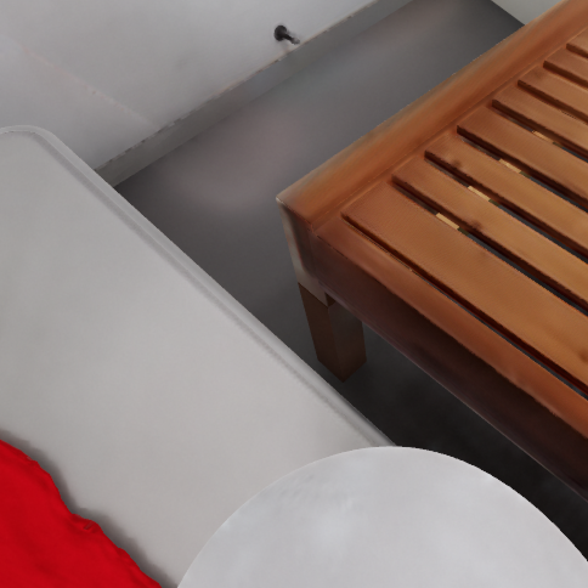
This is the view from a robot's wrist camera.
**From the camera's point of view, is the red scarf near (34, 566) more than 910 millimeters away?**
No

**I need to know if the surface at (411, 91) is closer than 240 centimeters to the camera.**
Yes

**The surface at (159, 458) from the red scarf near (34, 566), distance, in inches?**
It comes to 3.8 inches.

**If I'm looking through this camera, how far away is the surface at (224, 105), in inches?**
Approximately 68.7 inches.

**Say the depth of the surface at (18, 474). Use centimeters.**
Roughly 47.1 centimeters.

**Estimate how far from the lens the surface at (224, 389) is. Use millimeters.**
Roughly 498 millimeters.

